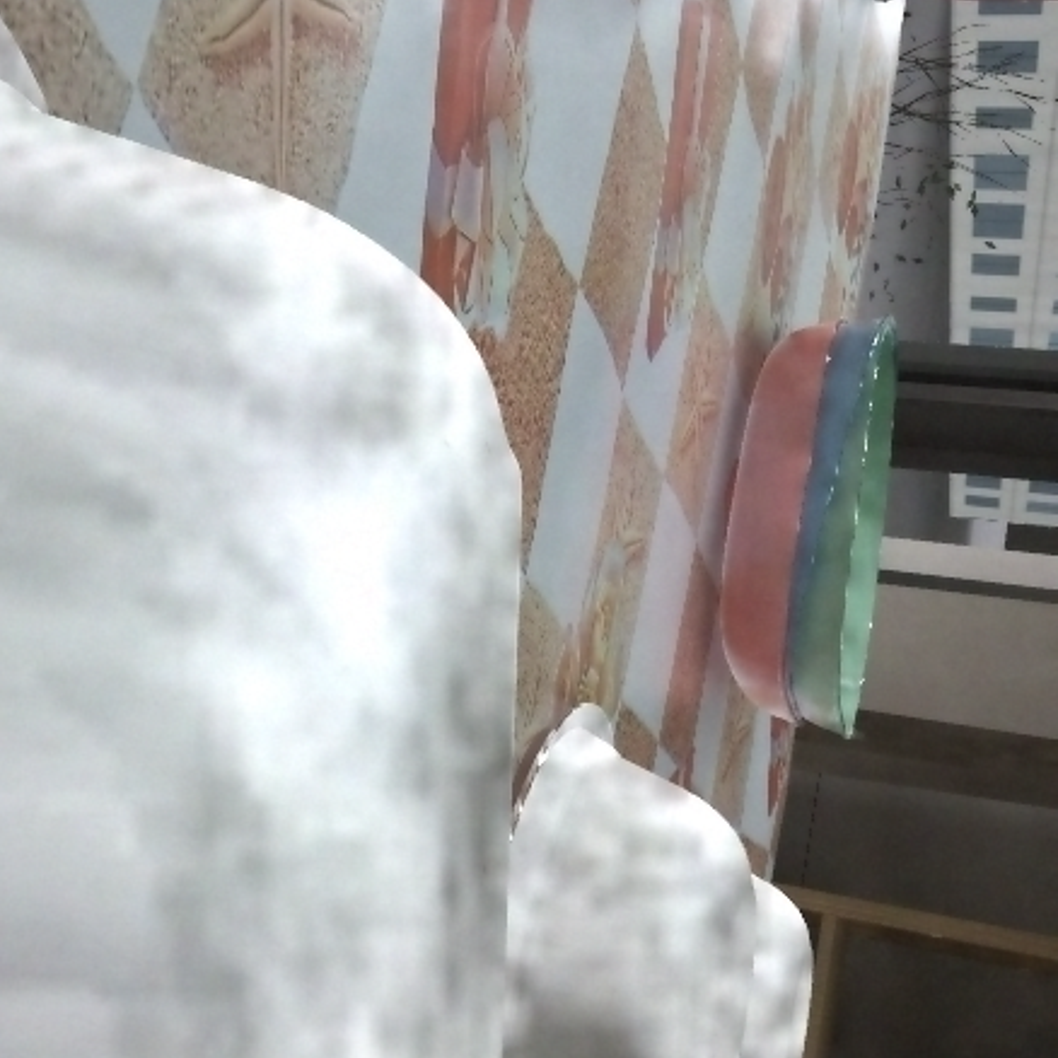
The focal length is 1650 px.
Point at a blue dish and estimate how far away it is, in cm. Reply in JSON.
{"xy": [839, 394], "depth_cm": 56.0}
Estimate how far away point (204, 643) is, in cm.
8.1
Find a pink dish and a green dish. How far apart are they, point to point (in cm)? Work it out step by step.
Pink dish: at (798, 387), depth ≈ 56.7 cm
Green dish: at (839, 576), depth ≈ 54.4 cm
Difference across the image ≈ 6.5 cm
Depth difference = 56.7 - 54.4 = 2.3 cm
Total distance = √(difference across the image² + depth difference²) = √(6.5² + 2.3²) = 6.9 cm
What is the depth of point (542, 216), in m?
0.340
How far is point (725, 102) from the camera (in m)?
0.494
